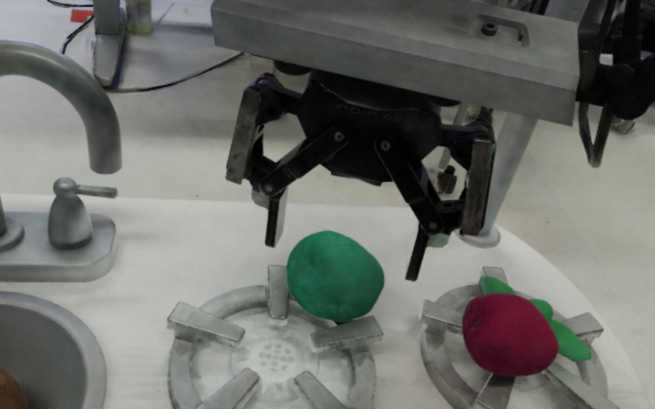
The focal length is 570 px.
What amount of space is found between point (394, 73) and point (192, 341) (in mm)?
230

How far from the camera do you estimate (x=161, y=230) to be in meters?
0.45

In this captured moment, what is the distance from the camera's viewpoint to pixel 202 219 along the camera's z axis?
47.2cm

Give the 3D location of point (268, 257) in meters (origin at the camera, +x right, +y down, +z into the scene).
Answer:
(-0.047, 0.042, 0.450)

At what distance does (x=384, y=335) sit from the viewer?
0.41m

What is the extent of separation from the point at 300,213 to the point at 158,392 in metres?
0.21

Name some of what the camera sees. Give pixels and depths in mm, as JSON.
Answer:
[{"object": "translucent bottle", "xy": [137, 1], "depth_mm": 1767}, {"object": "tap knob", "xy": [77, 232], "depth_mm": 393}, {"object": "tap spout", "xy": [68, 73], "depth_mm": 313}, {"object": "pink plush beet", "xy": [512, 321], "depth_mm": 337}]

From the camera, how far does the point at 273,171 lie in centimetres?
33.4

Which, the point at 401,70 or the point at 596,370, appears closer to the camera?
the point at 401,70

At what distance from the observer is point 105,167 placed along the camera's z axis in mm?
348

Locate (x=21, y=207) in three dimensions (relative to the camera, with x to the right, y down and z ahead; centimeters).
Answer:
(-24.1, 0.2, 44.7)

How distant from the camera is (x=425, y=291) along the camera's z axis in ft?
1.48

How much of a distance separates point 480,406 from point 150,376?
20.2 centimetres

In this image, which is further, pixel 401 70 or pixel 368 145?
pixel 368 145

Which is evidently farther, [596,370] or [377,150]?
[596,370]

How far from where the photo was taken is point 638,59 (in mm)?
194

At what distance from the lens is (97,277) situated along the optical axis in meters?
0.40

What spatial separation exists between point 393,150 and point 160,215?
9.46 inches
